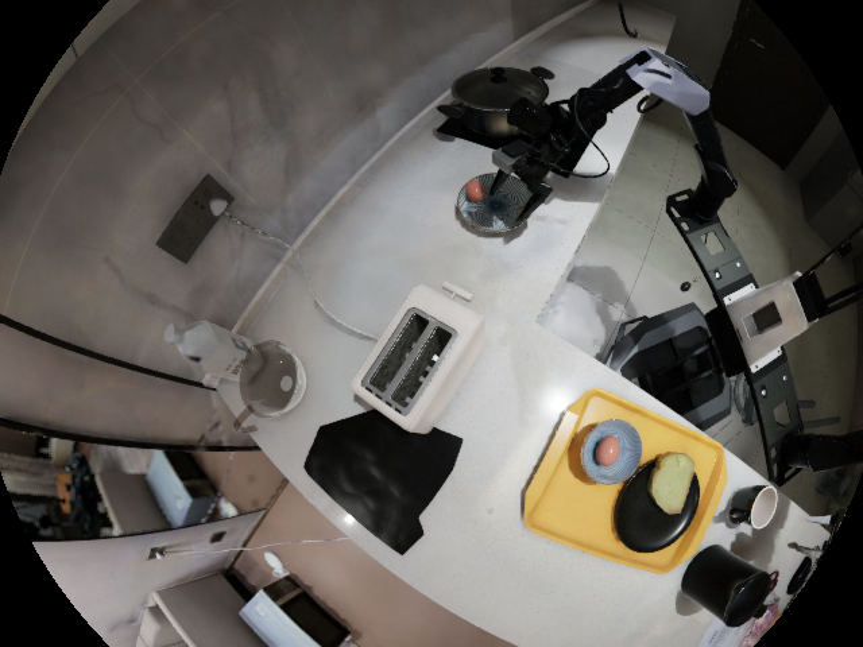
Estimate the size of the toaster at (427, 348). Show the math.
Physical size ≈ 22.7 cm
Endpoints: (385, 415), (465, 291)
Apparent size = sqrt((465 - 385)^2 + (415 - 291)^2) = 148 px
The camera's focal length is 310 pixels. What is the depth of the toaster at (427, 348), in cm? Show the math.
Distance from the camera = focal length * physical size / apparent size = 310 * 22.7 / 148 = 47.5 cm
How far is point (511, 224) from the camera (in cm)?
66.4
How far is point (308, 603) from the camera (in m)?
1.101
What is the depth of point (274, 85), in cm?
44.3
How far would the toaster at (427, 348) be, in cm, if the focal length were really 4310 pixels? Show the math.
Distance from the camera = focal length * physical size / apparent size = 4310 * 22.7 / 148 = 661.1 cm
